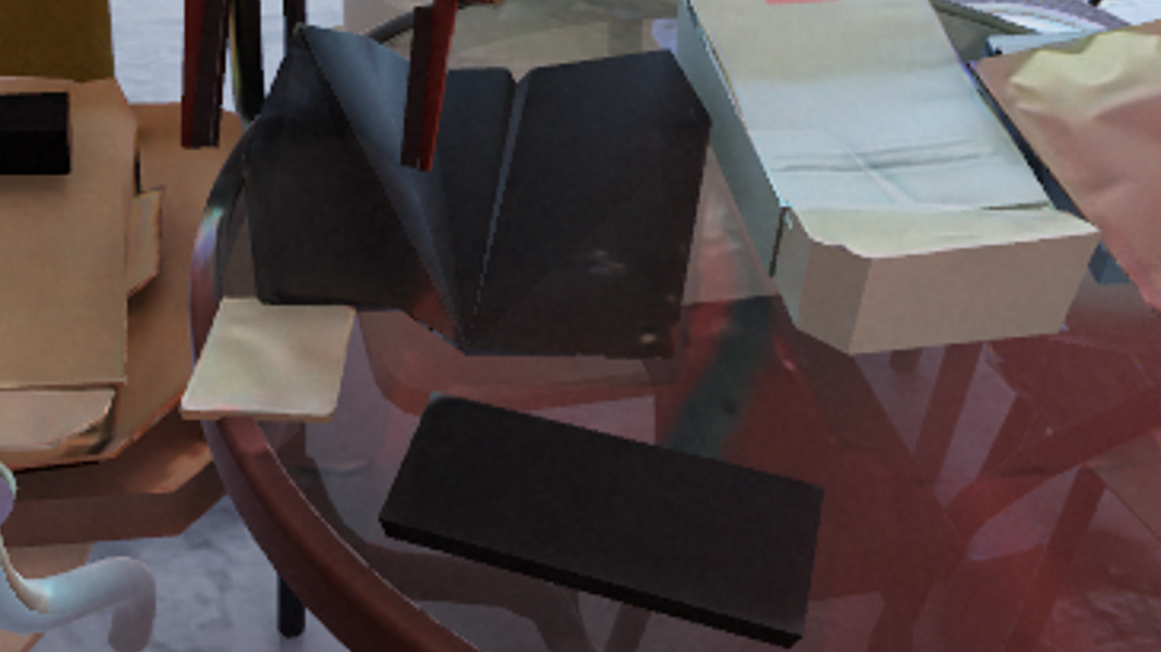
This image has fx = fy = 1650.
Q: How long is the black phone?
[A] 6.5 inches
[B] 14.1 inches
A: [A] 6.5 inches
Q: Tell me the width of the small flat cream square in the real world.
[A] 2.4 inches
[B] 4.6 inches
[C] 1.2 inches
A: [A] 2.4 inches
